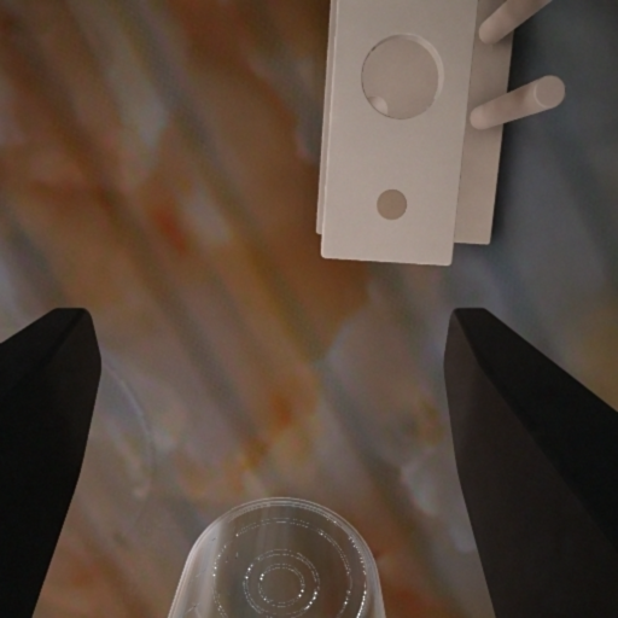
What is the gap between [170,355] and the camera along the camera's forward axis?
0.863 feet

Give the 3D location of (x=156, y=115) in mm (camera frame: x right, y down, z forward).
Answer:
(-56, -72, 246)

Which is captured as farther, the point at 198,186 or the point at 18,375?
the point at 198,186

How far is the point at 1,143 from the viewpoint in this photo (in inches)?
9.76

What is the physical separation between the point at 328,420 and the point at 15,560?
20.5 centimetres

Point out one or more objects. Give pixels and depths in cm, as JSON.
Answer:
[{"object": "wooden test tube rack", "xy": [435, 186], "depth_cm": 16.7}]

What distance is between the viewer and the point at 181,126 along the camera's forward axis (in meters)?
0.246

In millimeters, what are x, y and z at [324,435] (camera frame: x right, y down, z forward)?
(6, 51, 269)

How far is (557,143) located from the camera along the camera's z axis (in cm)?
24.7

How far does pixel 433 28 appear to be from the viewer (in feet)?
0.525

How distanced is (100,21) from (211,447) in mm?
167

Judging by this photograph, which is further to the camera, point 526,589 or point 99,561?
point 99,561

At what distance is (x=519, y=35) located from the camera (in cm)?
24.0

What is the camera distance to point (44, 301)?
0.850 ft

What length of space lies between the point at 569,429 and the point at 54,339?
55mm

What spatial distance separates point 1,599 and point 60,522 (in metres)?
0.012

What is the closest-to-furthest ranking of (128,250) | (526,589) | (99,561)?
(526,589), (128,250), (99,561)

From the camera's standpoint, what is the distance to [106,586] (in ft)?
0.925
